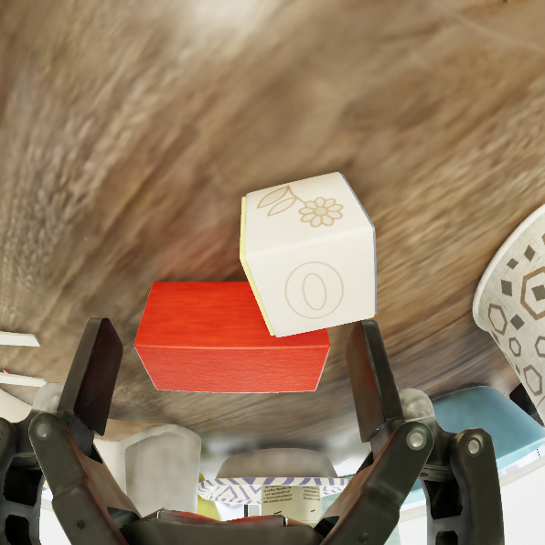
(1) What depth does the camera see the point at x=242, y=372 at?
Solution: Roughly 97 mm.
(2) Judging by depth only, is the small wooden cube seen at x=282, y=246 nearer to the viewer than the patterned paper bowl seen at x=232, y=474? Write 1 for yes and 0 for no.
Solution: 1
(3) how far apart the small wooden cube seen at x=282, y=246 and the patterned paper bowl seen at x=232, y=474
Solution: 236 mm or so.
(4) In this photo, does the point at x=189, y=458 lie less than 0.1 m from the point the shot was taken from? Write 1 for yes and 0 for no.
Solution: 0
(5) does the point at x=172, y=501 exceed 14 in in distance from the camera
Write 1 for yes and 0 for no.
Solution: 0
